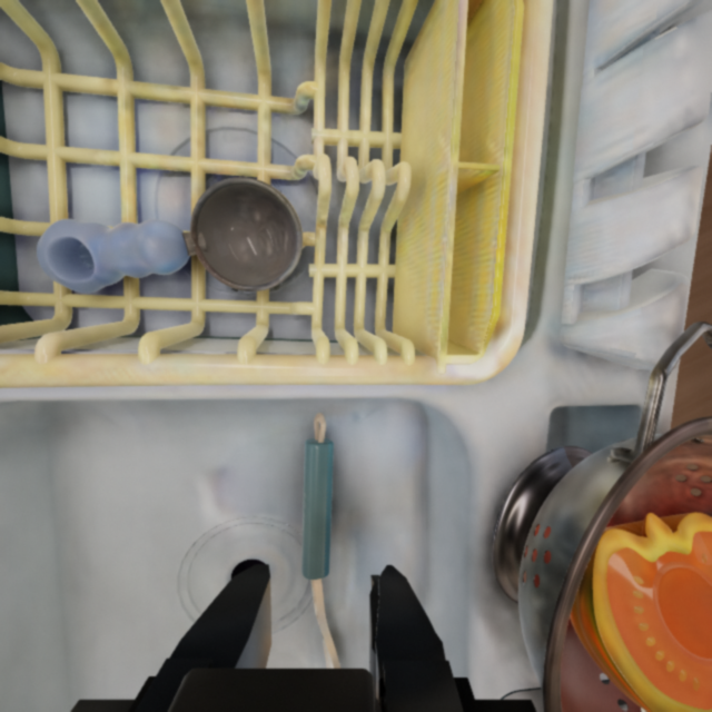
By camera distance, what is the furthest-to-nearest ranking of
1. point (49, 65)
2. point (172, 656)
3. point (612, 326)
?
point (49, 65) → point (612, 326) → point (172, 656)

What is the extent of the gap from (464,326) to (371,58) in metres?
0.10

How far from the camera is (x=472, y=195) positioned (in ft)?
0.40

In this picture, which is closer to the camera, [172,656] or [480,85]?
[172,656]

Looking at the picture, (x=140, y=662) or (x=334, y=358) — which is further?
(x=140, y=662)

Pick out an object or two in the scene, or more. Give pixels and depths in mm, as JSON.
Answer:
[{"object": "slotted spatula", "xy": [315, 517], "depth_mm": 165}, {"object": "yellow dish drainer", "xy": [460, 97], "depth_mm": 103}, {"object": "grey scoop", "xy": [269, 233], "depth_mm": 146}]

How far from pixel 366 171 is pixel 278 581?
189 mm

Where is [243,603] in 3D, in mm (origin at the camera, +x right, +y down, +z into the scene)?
(-31, 68, 104)

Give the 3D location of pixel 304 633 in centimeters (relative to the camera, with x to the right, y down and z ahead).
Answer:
(-2.6, 14.1, 19.1)

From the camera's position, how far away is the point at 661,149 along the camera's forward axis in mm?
120

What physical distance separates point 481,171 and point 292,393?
8.6cm

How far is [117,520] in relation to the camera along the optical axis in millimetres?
172

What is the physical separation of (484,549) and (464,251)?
0.10m

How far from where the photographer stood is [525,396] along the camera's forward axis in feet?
0.41

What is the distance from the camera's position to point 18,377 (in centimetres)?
9.6

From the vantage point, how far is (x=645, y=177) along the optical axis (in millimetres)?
117

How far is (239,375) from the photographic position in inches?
4.08

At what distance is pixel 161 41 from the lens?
0.14 meters
